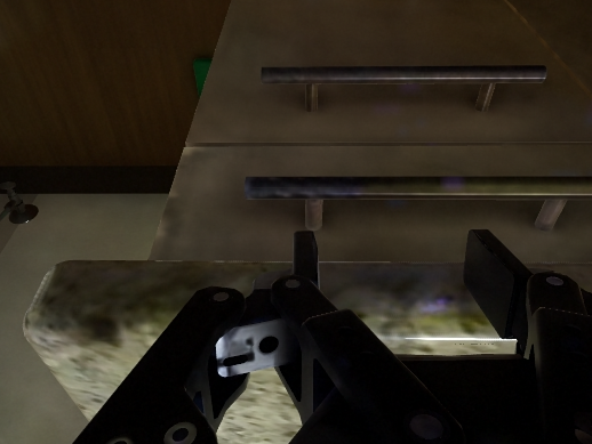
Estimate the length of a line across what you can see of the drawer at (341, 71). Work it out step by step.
Real span ≈ 29.7 cm
Edge pixels: (208, 72), (566, 70)
Span in the image = √((566 − 208)² + (72 − 70)²) = 358 px
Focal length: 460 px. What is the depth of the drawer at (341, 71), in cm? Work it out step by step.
Distance from the camera = focal length × real span ÷ span in the image = 460 × 29.7 ÷ 358 = 38.2 cm
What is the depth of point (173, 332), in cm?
10.2
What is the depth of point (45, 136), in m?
1.114
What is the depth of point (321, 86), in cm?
36.7
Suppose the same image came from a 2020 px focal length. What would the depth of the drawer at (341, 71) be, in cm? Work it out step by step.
Distance from the camera = focal length × real span ÷ span in the image = 2020 × 29.7 ÷ 358 = 167.6 cm
